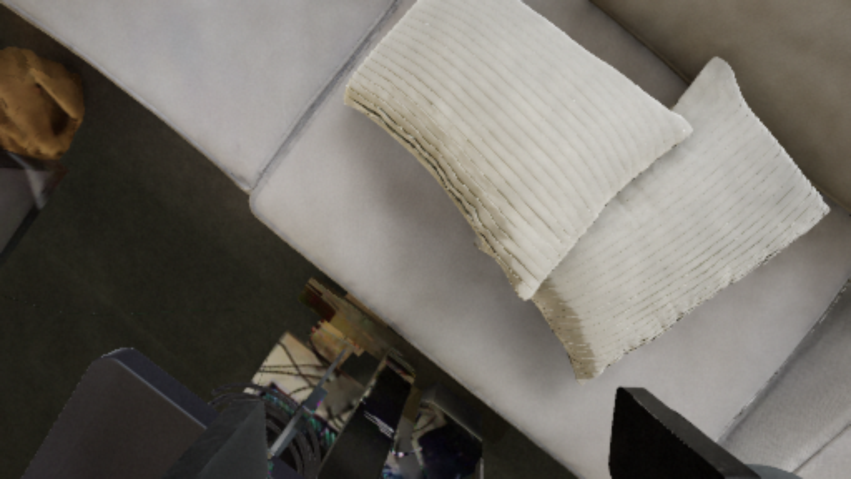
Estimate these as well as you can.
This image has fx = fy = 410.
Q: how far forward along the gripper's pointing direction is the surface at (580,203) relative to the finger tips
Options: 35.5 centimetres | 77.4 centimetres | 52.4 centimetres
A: 35.5 centimetres
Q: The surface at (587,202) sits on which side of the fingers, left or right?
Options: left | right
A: right
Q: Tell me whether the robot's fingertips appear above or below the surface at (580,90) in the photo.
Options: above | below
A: below
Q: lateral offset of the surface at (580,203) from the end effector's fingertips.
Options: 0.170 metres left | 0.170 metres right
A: 0.170 metres right
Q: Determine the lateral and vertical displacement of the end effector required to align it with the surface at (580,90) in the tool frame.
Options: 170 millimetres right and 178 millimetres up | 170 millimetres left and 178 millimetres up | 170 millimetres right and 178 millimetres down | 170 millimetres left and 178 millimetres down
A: 170 millimetres right and 178 millimetres up
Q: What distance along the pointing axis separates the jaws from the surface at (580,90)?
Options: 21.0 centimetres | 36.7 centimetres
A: 36.7 centimetres
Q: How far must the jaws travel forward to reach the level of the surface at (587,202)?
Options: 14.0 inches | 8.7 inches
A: 14.0 inches
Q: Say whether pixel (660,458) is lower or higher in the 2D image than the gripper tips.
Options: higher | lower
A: lower
